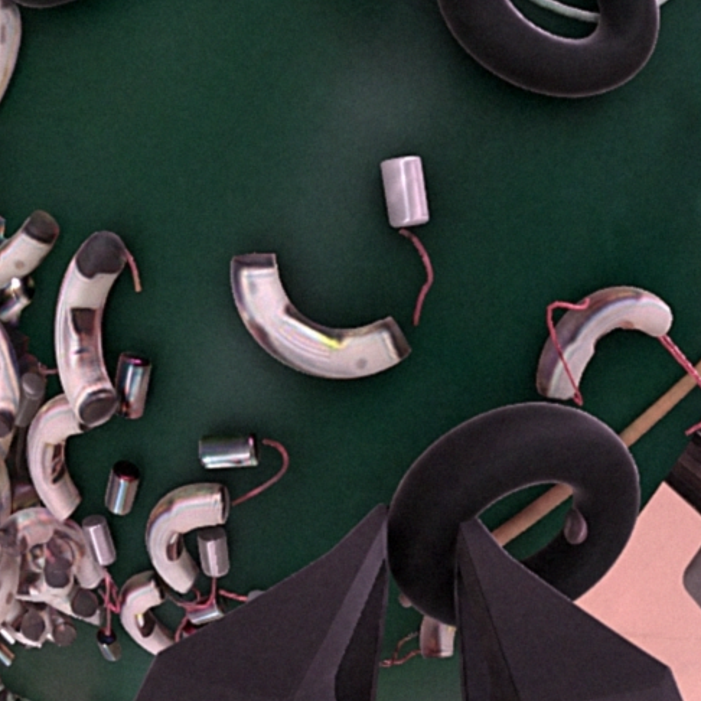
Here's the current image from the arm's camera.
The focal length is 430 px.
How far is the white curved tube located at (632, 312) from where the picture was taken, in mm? 116 mm
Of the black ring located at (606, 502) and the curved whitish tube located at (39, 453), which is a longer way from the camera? the curved whitish tube
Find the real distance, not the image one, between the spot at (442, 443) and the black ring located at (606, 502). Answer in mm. 46 mm
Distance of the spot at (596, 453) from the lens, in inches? 3.3 in
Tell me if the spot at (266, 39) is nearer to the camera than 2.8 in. no
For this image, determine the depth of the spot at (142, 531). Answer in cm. 15.3 cm
